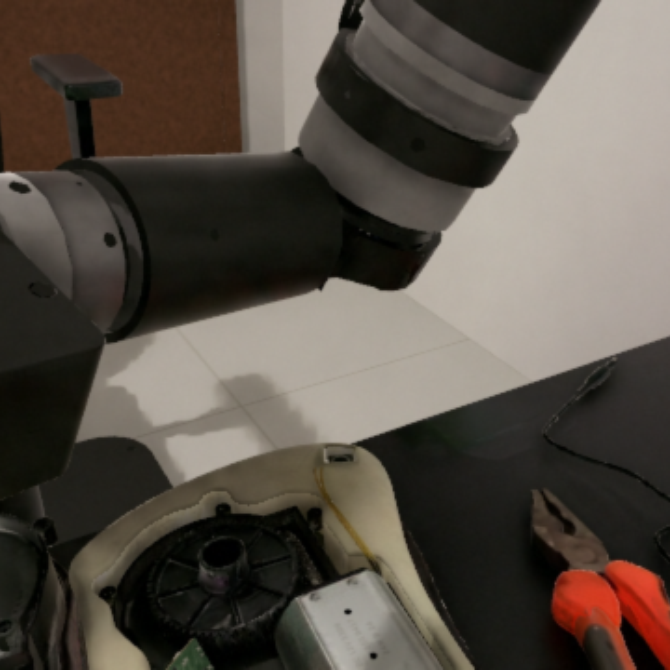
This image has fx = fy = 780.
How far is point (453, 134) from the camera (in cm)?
25.6
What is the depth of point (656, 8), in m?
1.545
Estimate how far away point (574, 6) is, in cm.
24.1
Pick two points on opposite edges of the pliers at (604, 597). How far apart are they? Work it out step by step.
Physical size: about 5.1 cm
Edges: (564, 628), (643, 568)
Apparent size = sqrt((643 - 564)^2 + (628 - 568)^2) = 99 px
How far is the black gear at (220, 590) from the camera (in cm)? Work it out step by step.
Physical size: about 6.4 cm
Edges: (150, 608), (301, 570)
Apparent size = sqrt((301 - 150)^2 + (608 - 570)^2) = 156 px
Depth = focal length * physical size / apparent size = 780 * 6.4 / 156 = 32.0 cm
